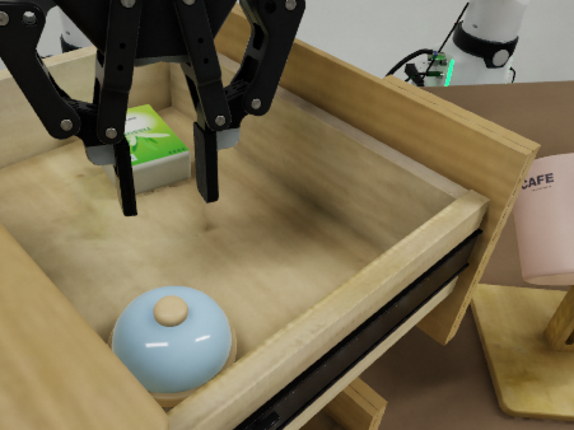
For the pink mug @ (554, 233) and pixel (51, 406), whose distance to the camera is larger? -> The pink mug @ (554, 233).
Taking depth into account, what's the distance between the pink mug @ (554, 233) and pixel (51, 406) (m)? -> 0.411 m.
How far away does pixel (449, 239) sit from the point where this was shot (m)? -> 0.294 m.
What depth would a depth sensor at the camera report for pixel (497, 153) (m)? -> 0.297 m.
